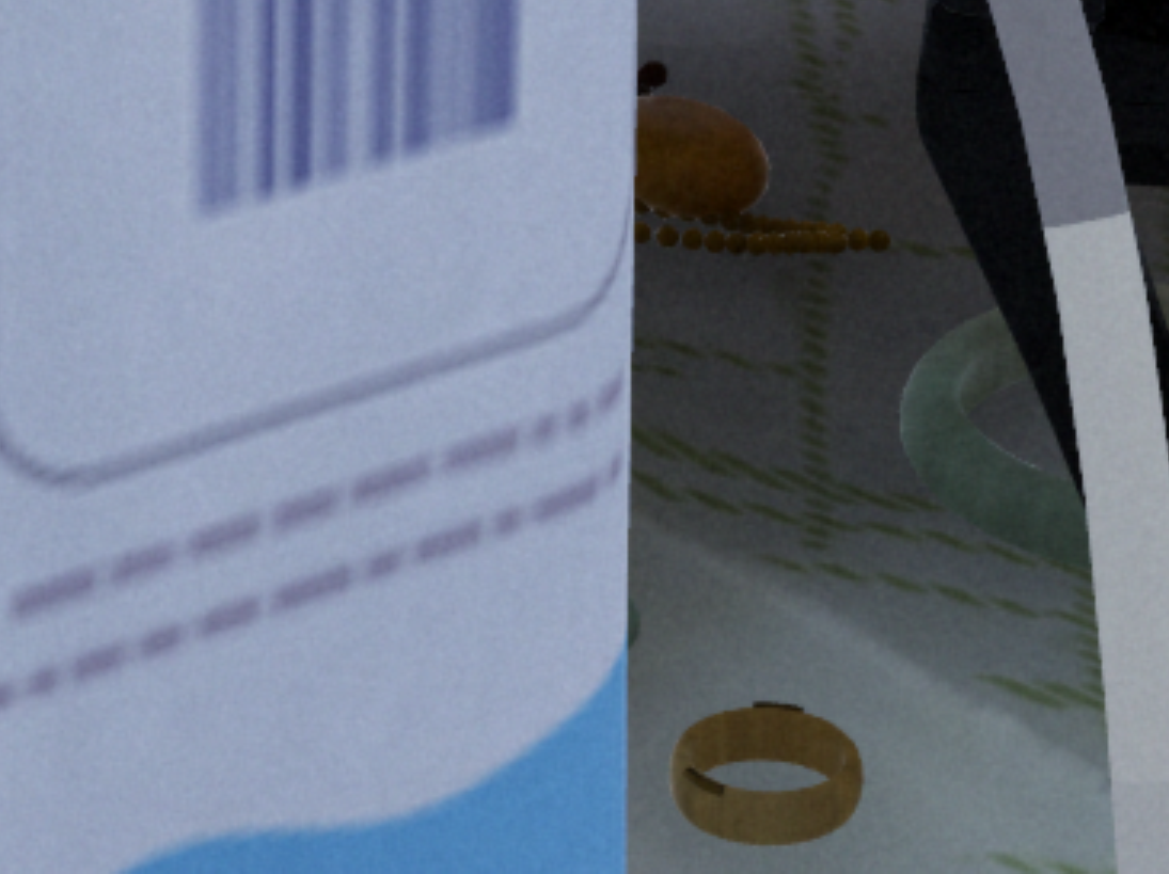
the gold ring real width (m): 0.022
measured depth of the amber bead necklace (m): 0.831
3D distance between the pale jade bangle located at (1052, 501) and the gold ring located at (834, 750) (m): 0.062
